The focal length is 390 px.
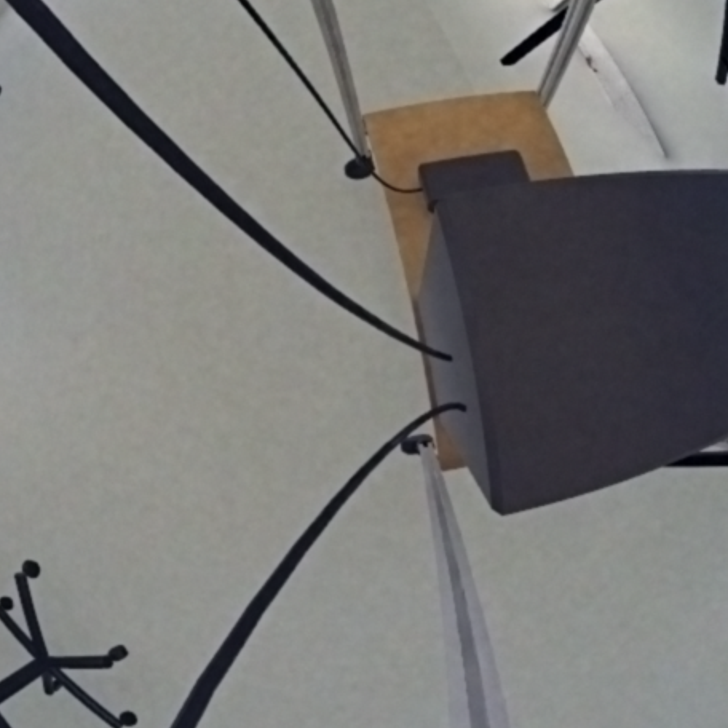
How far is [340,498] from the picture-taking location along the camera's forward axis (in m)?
0.12

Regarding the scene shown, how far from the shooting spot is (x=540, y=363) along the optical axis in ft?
0.55

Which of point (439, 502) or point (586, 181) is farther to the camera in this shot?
point (439, 502)

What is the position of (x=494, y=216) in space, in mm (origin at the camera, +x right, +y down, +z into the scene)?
(64, -69, 170)

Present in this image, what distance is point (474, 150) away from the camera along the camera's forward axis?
1.516 ft

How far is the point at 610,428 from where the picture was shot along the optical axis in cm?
16.4

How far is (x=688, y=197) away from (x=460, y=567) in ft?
0.83

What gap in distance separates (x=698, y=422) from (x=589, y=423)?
0.251ft

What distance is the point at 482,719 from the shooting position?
0.09m

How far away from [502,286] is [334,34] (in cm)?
34.2

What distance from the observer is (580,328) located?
0.545 ft

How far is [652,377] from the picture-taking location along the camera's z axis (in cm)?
16.2

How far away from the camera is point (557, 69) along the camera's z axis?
0.38m

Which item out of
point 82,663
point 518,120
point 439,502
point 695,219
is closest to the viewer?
point 695,219

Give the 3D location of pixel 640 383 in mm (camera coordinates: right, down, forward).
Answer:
(141, 11, 162)

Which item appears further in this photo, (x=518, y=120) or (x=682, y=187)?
(x=518, y=120)

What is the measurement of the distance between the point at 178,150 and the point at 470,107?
1.813 feet

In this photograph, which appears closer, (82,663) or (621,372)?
(621,372)

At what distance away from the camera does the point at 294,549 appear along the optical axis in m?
0.10

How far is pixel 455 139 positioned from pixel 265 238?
0.49m

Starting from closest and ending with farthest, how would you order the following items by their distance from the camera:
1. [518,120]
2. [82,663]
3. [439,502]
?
[439,502] → [518,120] → [82,663]

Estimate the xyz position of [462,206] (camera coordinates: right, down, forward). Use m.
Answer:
(0.048, -0.074, 0.172)

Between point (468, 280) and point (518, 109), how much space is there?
47.1cm
